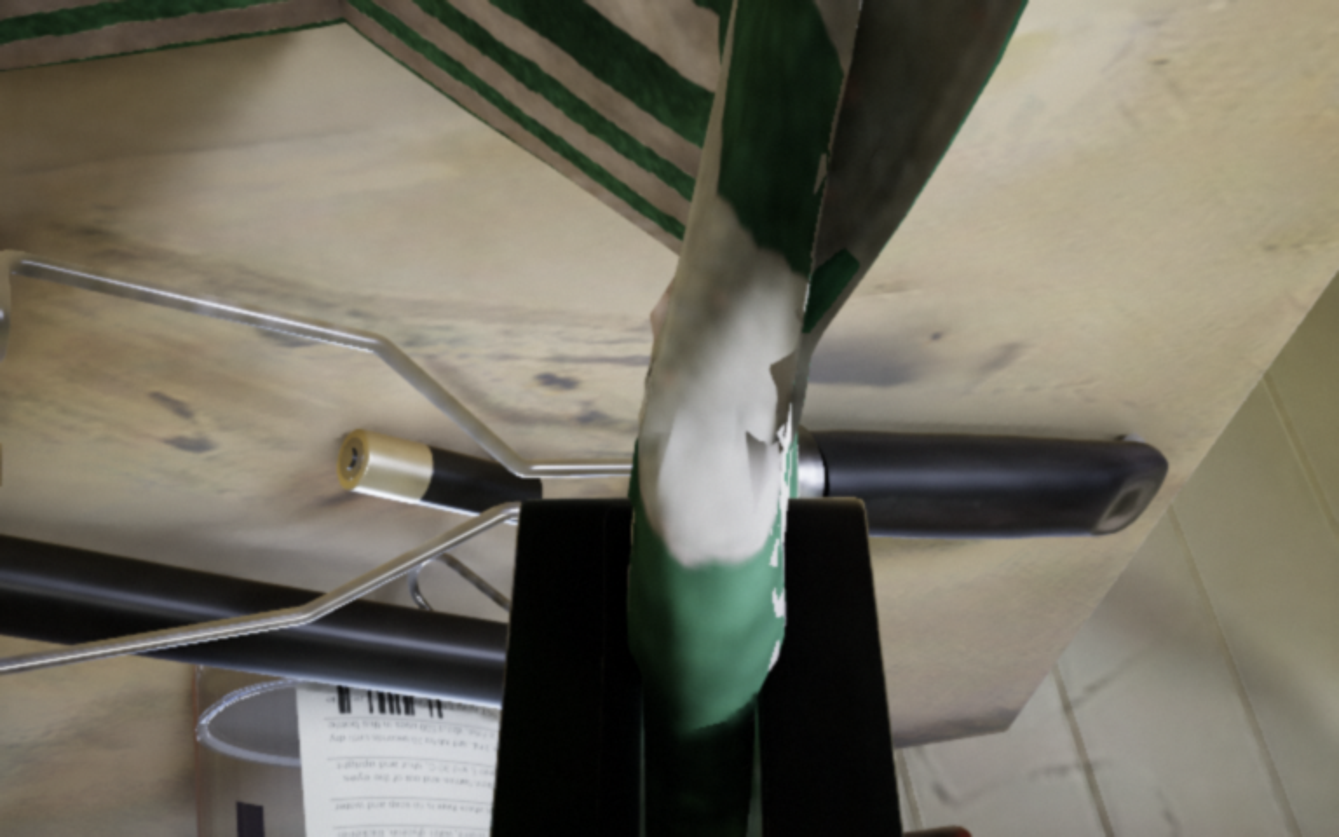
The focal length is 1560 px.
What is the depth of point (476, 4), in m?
0.21
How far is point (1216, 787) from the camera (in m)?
0.70
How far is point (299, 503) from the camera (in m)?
0.38
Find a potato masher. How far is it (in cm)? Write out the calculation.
Location: (966, 504)
Endpoints: (980, 538), (982, 434)
Span in the image = √((982 − 980)² + (538 − 434)²) = 104 px
Real span ≈ 2.7 cm
Depth = focal length × real span ÷ span in the image = 1560 × 2.7 ÷ 104 = 40.5 cm
